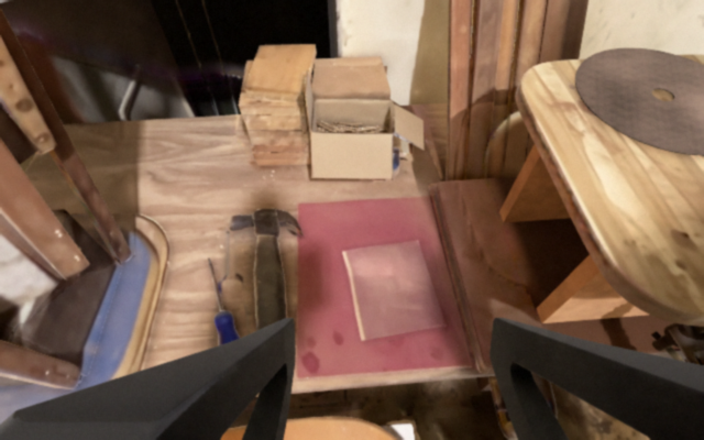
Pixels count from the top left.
### Quick one: depth of the blue handled screwdriver at (228, 336) in cm?
47.4

### Pick the nearer of the wood block at (274, 66) and the round brown sanding disc at (617, 80).
round brown sanding disc

### Depth estimate for the red rectangular sheet at (319, 351), please. In cm, please.
48.4

### Check if the surface at (546, 363) is closer to camera than the surface at (74, 353). Yes or no?
yes

### Let me check the distance from the surface at (365, 141) to the pale pinkish square sheet at (382, 272). In cm, please.
20.5

### Camera-to-pale pinkish square sheet at (382, 272) range in cm?
54.7

### Tell me the distance between the camera and the surface at (596, 160). In cm, please.
35.9

